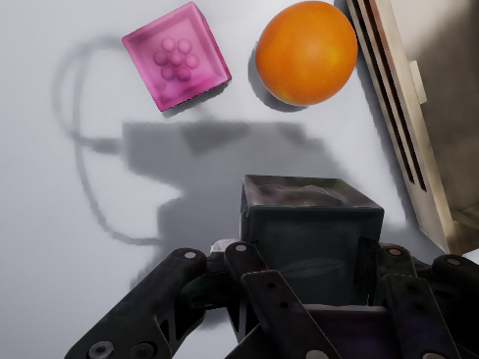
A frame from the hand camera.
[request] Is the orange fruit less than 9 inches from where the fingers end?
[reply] Yep.
